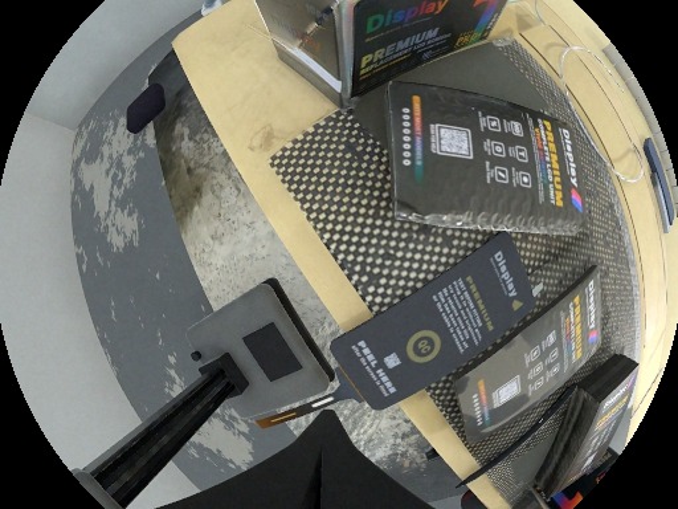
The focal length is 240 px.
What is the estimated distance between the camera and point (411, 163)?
0.127 metres

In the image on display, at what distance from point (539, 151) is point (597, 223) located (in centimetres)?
12.9

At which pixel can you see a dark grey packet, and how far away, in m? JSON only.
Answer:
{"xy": [534, 343], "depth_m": 0.139}

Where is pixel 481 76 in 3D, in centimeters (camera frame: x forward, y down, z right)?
(14.8, -16.4, 13.1)

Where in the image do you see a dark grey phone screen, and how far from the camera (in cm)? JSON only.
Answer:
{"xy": [330, 399], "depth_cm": 16.0}

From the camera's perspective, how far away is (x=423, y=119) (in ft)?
0.414

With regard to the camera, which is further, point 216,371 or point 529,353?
point 216,371

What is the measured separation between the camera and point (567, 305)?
13.5cm

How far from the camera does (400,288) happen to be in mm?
157

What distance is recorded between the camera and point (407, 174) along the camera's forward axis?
12.8 cm

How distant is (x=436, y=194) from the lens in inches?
5.00

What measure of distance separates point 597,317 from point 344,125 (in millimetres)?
305

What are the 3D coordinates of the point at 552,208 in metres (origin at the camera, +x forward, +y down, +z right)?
(0.122, -0.033, 0.157)

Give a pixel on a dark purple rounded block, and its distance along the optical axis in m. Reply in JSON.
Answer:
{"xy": [154, 105], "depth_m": 0.909}

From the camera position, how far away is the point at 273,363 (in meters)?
0.774

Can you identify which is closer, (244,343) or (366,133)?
(366,133)

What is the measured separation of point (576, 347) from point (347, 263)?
0.241 meters

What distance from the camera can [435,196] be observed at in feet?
0.417

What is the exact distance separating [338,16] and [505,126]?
0.430 ft

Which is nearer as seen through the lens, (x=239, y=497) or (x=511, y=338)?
(x=239, y=497)
